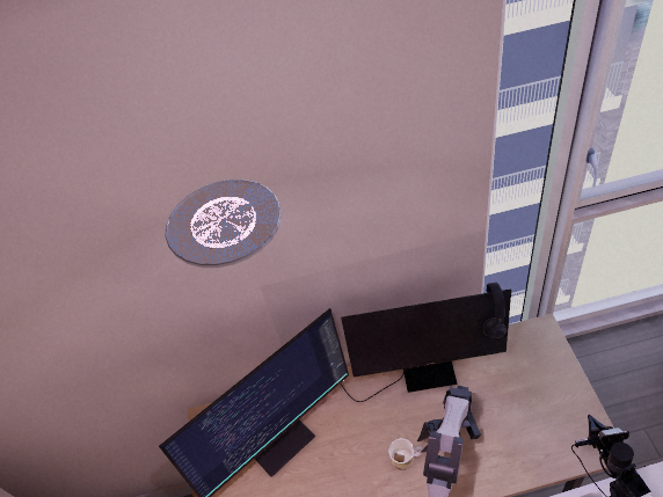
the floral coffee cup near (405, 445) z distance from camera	2.04 m
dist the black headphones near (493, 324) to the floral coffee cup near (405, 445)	0.49 m
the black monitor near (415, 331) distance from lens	2.02 m
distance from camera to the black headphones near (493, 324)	1.99 m
